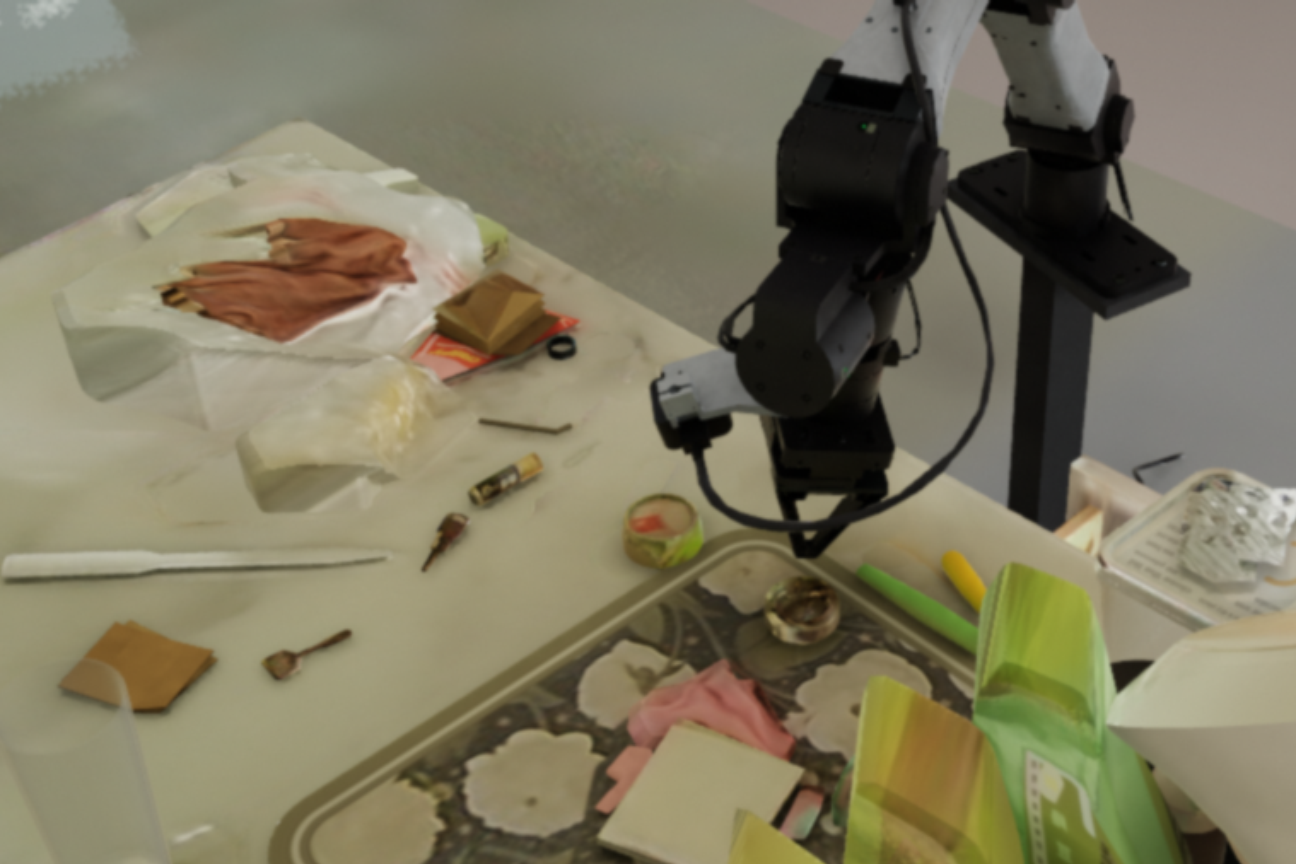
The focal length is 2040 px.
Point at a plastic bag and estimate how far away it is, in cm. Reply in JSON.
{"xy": [96, 308], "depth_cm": 145.3}
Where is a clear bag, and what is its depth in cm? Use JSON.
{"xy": [296, 458], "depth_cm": 134.2}
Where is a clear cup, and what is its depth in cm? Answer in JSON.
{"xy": [101, 815], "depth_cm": 103.5}
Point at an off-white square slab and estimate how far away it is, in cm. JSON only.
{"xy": [692, 818], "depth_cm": 112.7}
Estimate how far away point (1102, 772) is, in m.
0.910
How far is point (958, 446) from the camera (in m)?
1.074
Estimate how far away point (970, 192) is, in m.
1.624
